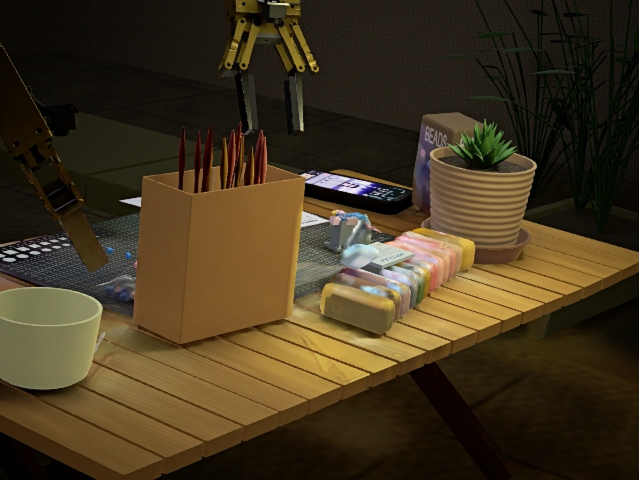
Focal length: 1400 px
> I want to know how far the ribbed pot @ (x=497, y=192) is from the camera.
approximately 1.59 meters
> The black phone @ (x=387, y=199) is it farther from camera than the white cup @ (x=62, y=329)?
yes
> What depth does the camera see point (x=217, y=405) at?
approximately 1.16 meters
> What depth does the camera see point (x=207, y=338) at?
approximately 1.30 meters
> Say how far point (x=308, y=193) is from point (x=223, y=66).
approximately 0.25 meters
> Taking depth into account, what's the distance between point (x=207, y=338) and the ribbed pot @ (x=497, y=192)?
approximately 0.45 meters
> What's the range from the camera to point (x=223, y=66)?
approximately 1.65 meters
